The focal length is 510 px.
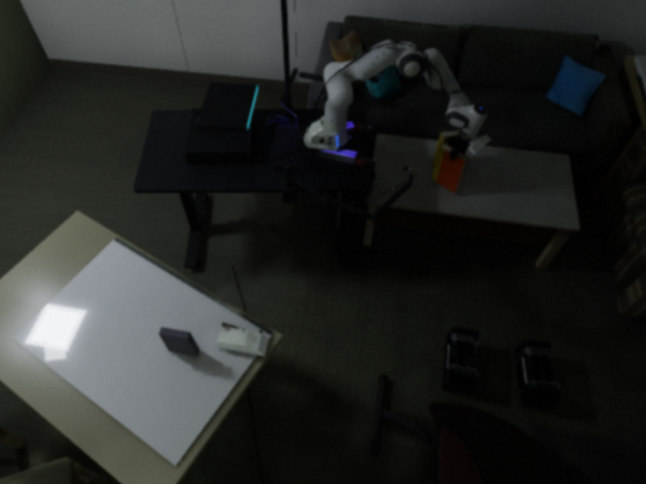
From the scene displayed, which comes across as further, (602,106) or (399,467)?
(602,106)

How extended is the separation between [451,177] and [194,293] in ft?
4.974

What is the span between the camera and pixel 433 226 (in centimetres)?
308.6

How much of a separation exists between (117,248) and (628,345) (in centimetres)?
270.0

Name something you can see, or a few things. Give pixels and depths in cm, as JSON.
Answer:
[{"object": "blue pillow", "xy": [569, 83], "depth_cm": 326.4}, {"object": "white box", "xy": [256, 344], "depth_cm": 195.1}, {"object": "white rectangular sheet", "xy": [100, 344], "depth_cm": 199.1}, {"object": "dark grey box", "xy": [183, 337], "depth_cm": 184.4}]

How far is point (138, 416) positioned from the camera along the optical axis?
1.833 metres

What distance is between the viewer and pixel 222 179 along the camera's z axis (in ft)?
8.285

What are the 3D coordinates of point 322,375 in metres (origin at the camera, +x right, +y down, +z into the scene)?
(-0.008, 0.716, 2.731)

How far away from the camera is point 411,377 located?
274.2cm

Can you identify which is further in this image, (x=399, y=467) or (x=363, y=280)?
(x=363, y=280)

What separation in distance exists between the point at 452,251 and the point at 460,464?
130.8 centimetres

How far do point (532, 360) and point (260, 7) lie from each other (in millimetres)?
2830

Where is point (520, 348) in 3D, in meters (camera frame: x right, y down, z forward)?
(1.017, 0.552, 2.726)

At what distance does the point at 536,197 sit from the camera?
288.7 cm

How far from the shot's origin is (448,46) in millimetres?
3302

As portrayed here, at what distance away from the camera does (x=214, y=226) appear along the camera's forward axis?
328.8cm

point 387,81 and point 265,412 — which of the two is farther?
point 387,81

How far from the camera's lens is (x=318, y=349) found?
2.816m
